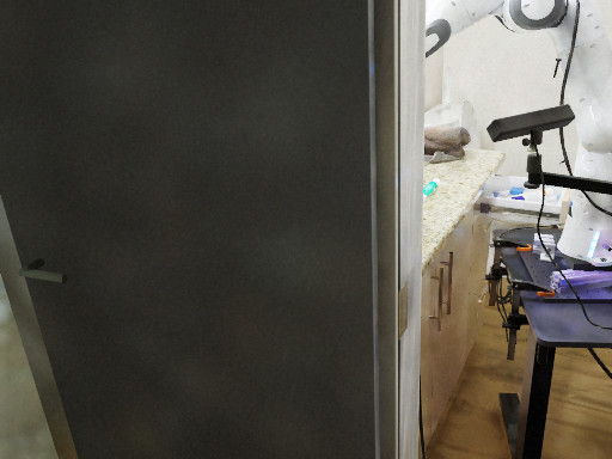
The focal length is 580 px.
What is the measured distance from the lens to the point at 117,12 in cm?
95.3

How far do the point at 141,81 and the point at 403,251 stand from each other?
53.6 centimetres

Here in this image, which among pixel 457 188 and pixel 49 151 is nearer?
pixel 49 151

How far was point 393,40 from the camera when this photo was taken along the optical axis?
840 mm

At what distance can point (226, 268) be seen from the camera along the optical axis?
1.090 meters

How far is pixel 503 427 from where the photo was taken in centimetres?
201.1

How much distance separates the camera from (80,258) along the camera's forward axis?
1.220 metres

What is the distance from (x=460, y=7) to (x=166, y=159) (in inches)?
29.35

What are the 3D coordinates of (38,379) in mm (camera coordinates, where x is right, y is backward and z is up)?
(-837, -1815, -470)

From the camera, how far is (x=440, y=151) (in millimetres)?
2086

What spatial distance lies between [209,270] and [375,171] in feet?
1.258

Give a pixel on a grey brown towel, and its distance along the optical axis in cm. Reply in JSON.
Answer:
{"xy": [450, 142], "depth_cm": 205.0}

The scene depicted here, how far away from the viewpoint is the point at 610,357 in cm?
231.8

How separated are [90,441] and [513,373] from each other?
1.574 metres

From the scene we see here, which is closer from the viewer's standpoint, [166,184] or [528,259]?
[166,184]

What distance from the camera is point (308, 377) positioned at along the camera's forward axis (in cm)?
112.8

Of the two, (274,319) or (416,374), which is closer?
(274,319)

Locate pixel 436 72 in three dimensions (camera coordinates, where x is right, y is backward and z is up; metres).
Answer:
(0.713, -3.157, 0.856)
